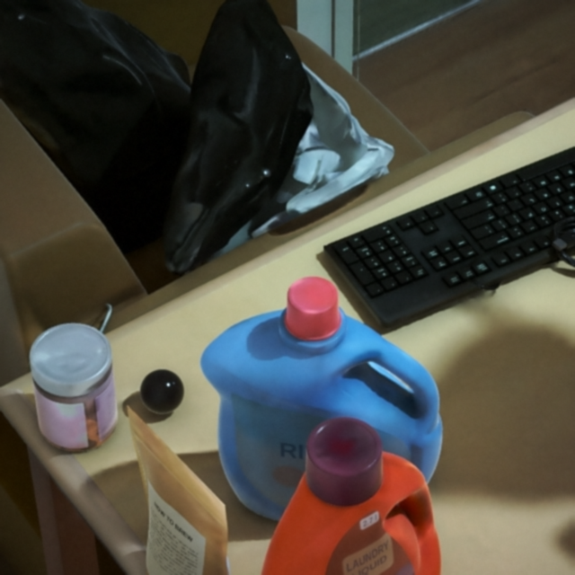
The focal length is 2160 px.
The black keyboard at (456, 260) lies at roughly 2.48 m from the camera.
The Euclidean distance from the brown paper pouch at (194, 512) to the small black ball at (155, 393) measures 0.28 m.
Comparing the small black ball at (155, 393) and the spot at (303, 496), the smaller distance from the camera belongs to the spot at (303, 496).
The image puts the brown paper pouch at (194, 512) at a depth of 2.07 m.
From the viewpoint of this photo, the spot at (386, 30) is 3.97 m away.
In camera coordinates, the spot at (520, 101) has a depth of 3.84 m.
The z-distance from the camera to the spot at (180, 93) is 2.88 m.
